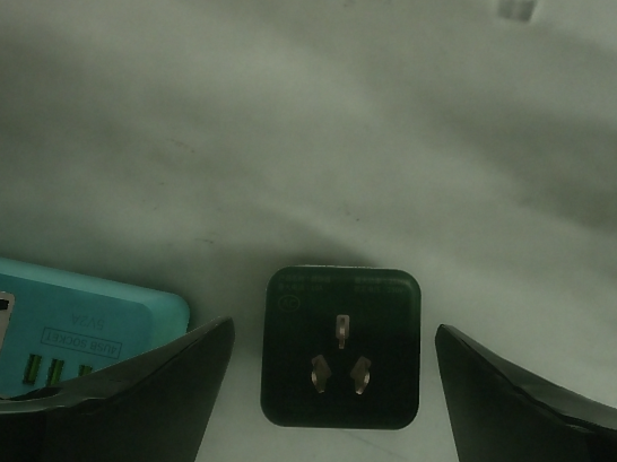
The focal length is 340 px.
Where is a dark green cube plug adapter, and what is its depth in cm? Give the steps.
Position in the image: (346, 317)
Edges: (338, 429), (343, 266)
Apparent size = √((343 − 338)² + (429 − 266)²) = 163 px
Actual size ≈ 5.6 cm
Distance from the camera = focal length × actual size / apparent size = 340 × 5.6 / 163 = 11.7 cm
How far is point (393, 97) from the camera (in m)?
0.188
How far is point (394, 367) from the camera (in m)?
0.121
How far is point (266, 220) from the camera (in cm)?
18.2
